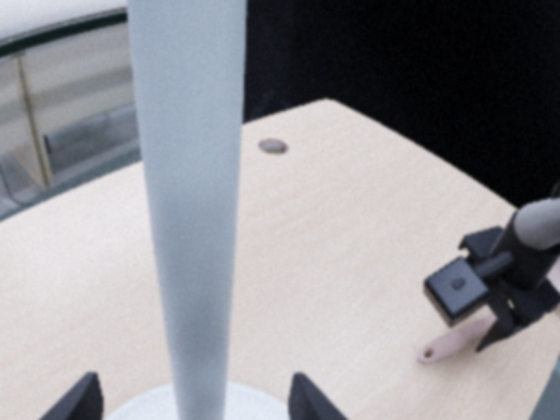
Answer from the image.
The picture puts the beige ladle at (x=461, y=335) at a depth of 41 centimeters.
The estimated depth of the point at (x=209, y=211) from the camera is 8 centimeters.
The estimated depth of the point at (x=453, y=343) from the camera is 40 centimeters.
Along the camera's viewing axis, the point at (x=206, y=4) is 6 centimeters out.
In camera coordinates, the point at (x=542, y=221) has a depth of 28 centimeters.
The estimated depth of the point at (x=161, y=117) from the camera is 7 centimeters.
